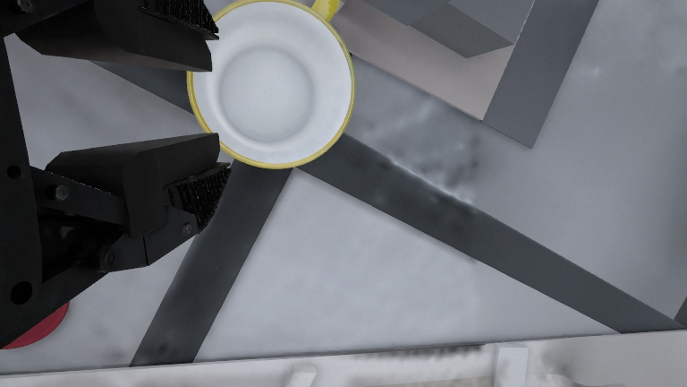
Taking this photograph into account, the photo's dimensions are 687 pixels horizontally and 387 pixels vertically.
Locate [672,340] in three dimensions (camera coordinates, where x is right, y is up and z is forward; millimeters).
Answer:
(429, -192, 492)

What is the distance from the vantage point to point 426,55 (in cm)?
34.0

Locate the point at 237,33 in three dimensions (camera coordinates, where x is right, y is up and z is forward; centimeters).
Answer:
(-6.9, 10.5, 24.7)

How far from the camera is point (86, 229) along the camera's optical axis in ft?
0.378

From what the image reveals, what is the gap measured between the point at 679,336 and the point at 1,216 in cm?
68.4

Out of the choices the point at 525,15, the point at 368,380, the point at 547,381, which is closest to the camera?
the point at 525,15

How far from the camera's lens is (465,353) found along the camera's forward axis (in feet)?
1.340

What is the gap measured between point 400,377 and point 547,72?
34.6 centimetres

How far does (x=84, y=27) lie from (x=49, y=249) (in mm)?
62

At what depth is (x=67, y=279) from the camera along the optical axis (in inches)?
3.97

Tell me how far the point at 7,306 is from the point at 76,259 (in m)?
0.044

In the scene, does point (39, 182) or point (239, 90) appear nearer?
point (39, 182)

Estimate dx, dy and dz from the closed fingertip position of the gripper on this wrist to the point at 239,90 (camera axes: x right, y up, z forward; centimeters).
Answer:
(-1.7, 3.8, 11.5)

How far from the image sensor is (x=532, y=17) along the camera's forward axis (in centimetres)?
36.5

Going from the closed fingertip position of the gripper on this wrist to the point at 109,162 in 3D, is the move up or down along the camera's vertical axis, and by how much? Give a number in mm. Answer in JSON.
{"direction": "down", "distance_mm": 36}

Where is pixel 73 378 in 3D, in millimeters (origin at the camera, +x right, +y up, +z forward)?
(-221, -151, 309)

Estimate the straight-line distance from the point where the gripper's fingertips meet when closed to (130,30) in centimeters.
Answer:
7.7

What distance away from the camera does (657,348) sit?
1.600ft

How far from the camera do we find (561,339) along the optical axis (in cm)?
44.1

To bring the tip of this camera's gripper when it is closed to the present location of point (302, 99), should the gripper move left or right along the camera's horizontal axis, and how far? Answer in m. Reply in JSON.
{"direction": "right", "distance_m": 0.033}

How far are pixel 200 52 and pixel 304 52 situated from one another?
129mm

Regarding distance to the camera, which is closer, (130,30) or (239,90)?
(130,30)

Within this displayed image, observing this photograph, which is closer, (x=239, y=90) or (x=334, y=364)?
(x=239, y=90)

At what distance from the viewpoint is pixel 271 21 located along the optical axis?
24.3 centimetres

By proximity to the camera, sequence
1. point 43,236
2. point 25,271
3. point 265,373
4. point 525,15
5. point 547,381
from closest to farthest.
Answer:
point 25,271 < point 43,236 < point 525,15 < point 265,373 < point 547,381

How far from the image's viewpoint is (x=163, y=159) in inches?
5.25

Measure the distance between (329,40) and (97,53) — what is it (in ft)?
0.498
